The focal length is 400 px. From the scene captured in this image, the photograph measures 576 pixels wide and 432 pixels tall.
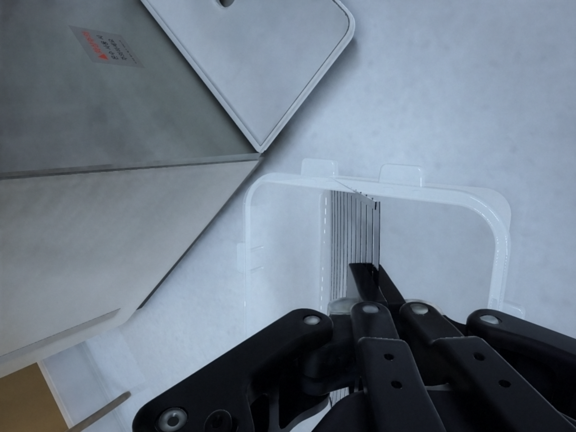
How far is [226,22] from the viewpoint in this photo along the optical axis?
0.848 feet

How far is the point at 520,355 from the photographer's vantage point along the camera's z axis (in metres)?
0.11

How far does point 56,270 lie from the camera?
0.23m

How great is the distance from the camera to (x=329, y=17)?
0.22 metres

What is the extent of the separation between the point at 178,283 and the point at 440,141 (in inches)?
10.06

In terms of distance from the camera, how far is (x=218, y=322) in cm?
34.6

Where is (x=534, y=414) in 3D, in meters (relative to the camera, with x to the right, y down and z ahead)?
(0.045, 0.036, 0.073)

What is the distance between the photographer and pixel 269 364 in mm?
94

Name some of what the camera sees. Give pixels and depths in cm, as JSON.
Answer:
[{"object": "light grey panel", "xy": [348, 36], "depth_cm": 21.6}, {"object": "slatted grate", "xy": [339, 221], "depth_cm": 20.9}, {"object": "hose", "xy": [100, 415], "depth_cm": 41.5}]

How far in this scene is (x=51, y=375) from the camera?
1.473ft

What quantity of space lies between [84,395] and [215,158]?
37.5 cm

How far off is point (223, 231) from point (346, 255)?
15.5 cm

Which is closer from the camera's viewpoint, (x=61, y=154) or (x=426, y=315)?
(x=426, y=315)

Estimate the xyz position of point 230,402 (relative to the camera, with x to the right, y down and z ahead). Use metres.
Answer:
(-0.012, 0.037, 0.081)

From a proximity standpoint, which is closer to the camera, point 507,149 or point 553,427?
point 553,427

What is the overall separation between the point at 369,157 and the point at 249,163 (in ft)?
0.26

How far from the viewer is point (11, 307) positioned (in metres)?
0.23

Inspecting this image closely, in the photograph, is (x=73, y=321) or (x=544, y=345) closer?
(x=544, y=345)
